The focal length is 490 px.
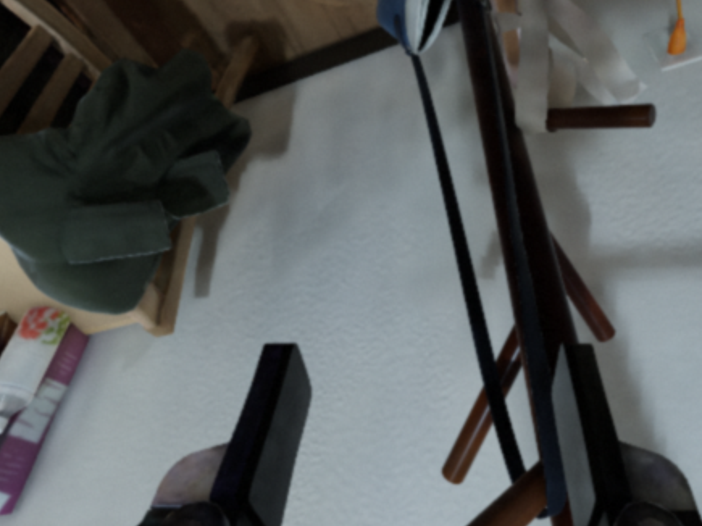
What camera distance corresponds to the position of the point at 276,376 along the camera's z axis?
11.4 cm

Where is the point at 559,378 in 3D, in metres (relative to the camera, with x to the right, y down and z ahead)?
(0.051, 0.028, 0.113)

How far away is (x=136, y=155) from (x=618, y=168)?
67.8 centimetres

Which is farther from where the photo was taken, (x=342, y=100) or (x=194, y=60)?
(x=342, y=100)

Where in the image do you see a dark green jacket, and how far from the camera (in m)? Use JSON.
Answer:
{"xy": [104, 225], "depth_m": 0.634}

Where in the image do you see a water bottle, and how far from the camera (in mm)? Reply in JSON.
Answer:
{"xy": [29, 336], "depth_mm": 953}

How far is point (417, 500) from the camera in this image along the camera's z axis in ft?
1.92

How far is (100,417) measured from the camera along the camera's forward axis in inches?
36.99

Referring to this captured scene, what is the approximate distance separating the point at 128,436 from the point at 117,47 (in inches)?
26.10

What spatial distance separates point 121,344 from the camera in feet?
3.38

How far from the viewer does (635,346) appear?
0.55 meters

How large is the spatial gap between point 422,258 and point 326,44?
82.4cm

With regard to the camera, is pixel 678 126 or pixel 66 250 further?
pixel 678 126

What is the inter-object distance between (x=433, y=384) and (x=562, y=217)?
313 millimetres

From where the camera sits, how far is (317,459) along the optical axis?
26.91 inches

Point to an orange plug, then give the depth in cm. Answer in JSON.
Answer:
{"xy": [675, 39], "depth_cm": 73.9}

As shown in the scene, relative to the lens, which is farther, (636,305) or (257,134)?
(257,134)

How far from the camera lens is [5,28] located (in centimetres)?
83.2

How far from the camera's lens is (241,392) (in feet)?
2.67

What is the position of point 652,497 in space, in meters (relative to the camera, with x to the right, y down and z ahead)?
(0.056, 0.044, 0.083)

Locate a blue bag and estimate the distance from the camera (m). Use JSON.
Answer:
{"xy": [404, 7], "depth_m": 0.635}
